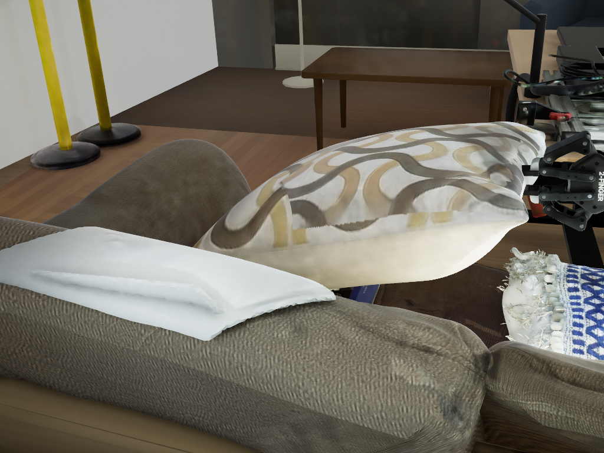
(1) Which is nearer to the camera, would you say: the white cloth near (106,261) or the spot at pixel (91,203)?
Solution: The white cloth near (106,261)
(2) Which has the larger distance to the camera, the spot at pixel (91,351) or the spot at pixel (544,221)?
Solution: The spot at pixel (544,221)
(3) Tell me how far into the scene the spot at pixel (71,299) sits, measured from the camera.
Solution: Roughly 61.7 centimeters
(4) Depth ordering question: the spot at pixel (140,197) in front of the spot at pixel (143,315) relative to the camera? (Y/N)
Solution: N
